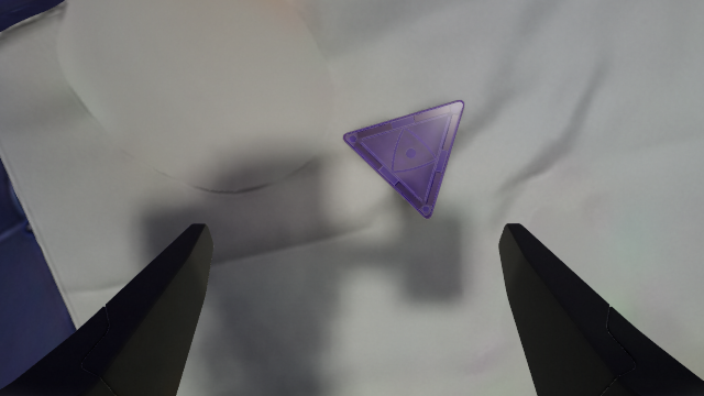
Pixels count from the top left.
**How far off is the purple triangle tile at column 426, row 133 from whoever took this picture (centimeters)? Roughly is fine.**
About 24 centimeters

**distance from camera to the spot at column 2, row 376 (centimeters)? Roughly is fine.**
About 24 centimeters

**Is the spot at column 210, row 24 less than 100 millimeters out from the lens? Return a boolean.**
False

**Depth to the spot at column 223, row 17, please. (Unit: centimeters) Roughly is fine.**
About 24 centimeters

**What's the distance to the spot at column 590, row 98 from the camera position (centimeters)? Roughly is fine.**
About 24 centimeters

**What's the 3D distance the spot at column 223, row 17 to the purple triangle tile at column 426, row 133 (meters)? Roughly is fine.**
About 0.13 meters

